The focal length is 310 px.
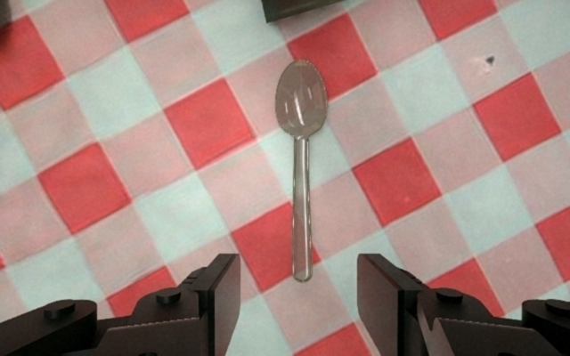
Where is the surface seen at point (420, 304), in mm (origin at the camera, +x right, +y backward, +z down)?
(27, -61, 25)

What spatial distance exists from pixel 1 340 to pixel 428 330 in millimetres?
69

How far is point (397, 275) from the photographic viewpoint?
3.22 inches

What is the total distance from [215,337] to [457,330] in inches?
2.09

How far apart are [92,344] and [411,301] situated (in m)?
0.07

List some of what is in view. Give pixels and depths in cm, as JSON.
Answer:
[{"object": "metal spoon", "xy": [298, 76], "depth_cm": 17.3}]

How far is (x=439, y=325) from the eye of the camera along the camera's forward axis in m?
0.04

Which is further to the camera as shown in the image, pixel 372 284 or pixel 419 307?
pixel 372 284

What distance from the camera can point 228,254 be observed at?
0.336 feet

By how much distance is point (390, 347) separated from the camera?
0.249 ft

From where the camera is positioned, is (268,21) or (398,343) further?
(268,21)

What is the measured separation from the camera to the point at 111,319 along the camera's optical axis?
0.214ft

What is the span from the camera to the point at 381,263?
0.302 ft

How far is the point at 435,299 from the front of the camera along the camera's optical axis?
0.209 ft

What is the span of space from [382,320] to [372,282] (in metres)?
0.01

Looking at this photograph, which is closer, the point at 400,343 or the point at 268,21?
the point at 400,343

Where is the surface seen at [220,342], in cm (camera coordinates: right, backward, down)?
(-1.6, -7.7, 4.1)

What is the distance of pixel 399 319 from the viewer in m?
0.07
